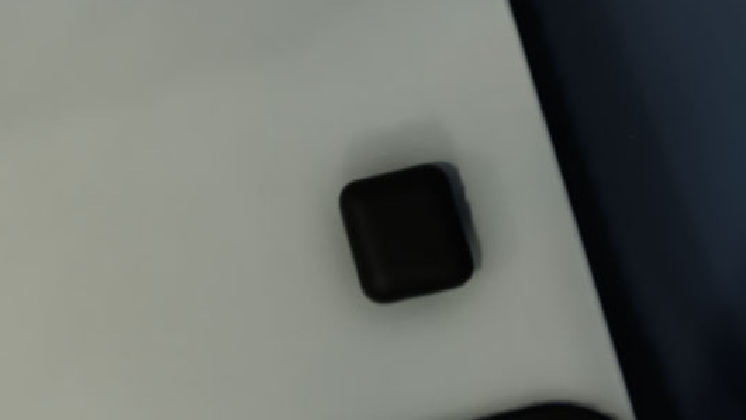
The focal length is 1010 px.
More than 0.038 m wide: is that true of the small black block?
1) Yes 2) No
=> 2
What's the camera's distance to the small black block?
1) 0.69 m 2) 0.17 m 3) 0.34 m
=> 2
